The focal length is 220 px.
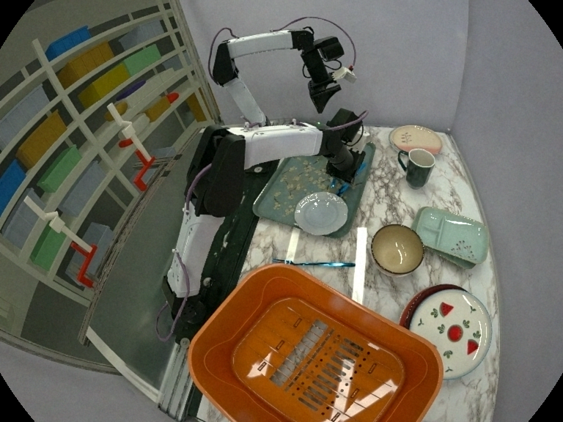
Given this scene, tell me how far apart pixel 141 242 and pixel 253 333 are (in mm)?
570

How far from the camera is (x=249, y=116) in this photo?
2.258ft

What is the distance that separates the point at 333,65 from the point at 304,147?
598mm

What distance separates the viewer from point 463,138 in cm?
64.4

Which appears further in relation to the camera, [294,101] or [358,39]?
[294,101]

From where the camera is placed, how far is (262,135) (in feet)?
1.10

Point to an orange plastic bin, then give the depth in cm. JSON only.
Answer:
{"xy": [257, 302], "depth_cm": 43.8}

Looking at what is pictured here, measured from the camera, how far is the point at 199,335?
327mm

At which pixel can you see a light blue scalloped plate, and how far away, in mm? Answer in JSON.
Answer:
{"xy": [328, 207], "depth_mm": 633}

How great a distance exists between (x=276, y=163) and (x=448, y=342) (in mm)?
774

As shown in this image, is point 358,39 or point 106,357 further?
point 358,39

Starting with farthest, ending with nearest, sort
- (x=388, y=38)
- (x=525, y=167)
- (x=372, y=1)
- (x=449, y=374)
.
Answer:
(x=388, y=38), (x=372, y=1), (x=525, y=167), (x=449, y=374)

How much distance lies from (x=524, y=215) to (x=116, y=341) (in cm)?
119.7

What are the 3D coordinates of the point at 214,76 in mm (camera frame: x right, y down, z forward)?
(-194, -389, 547)

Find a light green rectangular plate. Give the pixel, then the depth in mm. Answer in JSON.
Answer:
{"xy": [472, 238], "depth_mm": 443}

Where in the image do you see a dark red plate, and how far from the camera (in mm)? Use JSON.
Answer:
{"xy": [418, 301], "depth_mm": 395}

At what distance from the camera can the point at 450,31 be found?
1.485 ft

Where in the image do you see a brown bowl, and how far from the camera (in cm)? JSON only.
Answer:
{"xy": [392, 242], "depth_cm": 51.8}

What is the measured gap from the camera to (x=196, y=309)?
1.516ft

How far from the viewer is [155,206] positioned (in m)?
0.84

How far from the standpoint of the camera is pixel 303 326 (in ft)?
1.45

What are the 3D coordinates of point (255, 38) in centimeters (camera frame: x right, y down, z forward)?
(-7.2, -47.9, 48.9)
